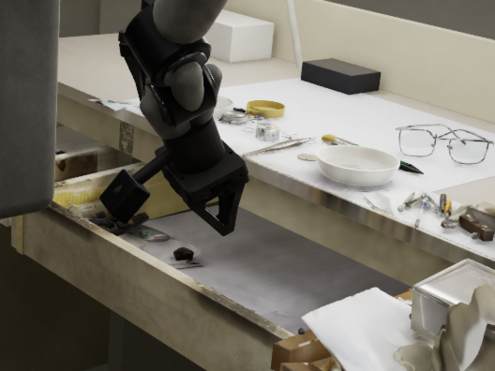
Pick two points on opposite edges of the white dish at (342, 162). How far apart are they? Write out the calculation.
True size ≈ 9.9 cm
Edge pixels: (317, 162), (398, 168)
Size in the image = √((398 - 317)² + (168 - 162)²) = 81 px
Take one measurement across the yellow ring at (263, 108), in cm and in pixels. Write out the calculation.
True size ≈ 5.8 cm
Edge pixels: (246, 105), (284, 112)
Size in the image = √((284 - 246)² + (112 - 105)²) = 39 px
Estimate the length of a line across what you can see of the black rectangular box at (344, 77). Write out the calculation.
True size ≈ 13.6 cm
Edge pixels: (301, 65), (378, 87)
Size in the image = √((378 - 301)² + (87 - 65)²) = 80 px
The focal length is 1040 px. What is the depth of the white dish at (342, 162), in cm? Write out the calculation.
Depth = focal length × true size / size in the image = 1040 × 9.9 / 81 = 127.1 cm
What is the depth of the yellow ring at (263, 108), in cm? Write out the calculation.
Depth = focal length × true size / size in the image = 1040 × 5.8 / 39 = 154.7 cm
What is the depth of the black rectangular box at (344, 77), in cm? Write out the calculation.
Depth = focal length × true size / size in the image = 1040 × 13.6 / 80 = 176.8 cm
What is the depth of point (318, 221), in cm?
127.5
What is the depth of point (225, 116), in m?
1.495
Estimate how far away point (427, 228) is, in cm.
114.7
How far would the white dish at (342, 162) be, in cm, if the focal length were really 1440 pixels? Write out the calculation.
Depth = focal length × true size / size in the image = 1440 × 9.9 / 81 = 176.0 cm
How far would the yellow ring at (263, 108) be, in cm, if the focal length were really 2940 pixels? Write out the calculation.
Depth = focal length × true size / size in the image = 2940 × 5.8 / 39 = 437.2 cm
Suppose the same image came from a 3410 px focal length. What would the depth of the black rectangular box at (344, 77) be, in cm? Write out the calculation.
Depth = focal length × true size / size in the image = 3410 × 13.6 / 80 = 579.7 cm
